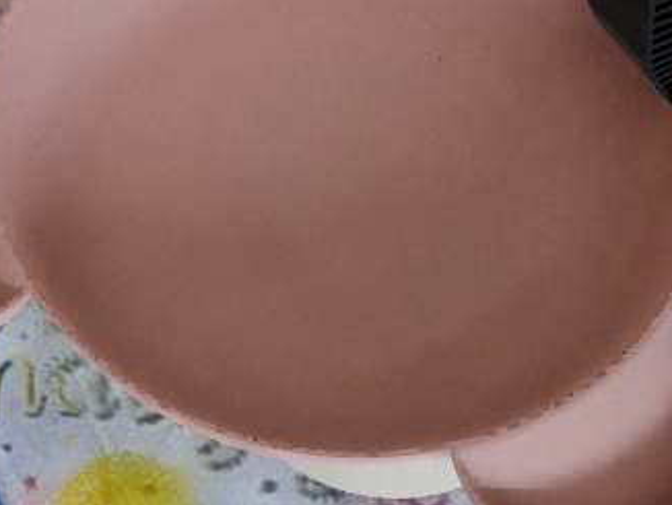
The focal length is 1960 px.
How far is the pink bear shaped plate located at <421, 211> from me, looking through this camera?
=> about 490 mm
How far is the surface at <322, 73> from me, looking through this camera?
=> about 506 mm
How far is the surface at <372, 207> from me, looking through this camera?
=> about 490 mm
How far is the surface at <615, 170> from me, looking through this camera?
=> about 496 mm
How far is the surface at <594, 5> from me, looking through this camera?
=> about 482 mm
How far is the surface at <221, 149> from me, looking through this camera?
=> about 495 mm
